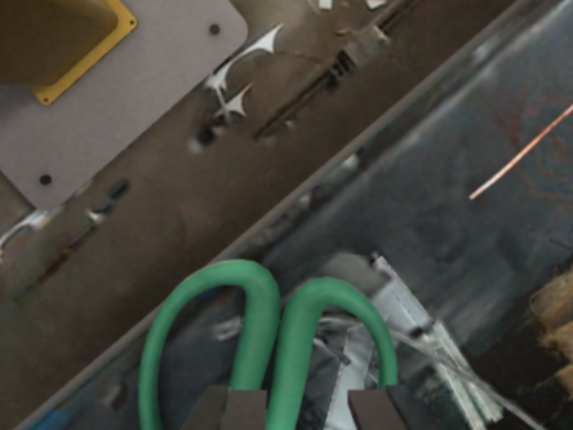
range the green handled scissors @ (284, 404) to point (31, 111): 98 cm
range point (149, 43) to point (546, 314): 94 cm
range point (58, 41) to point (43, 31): 9 cm
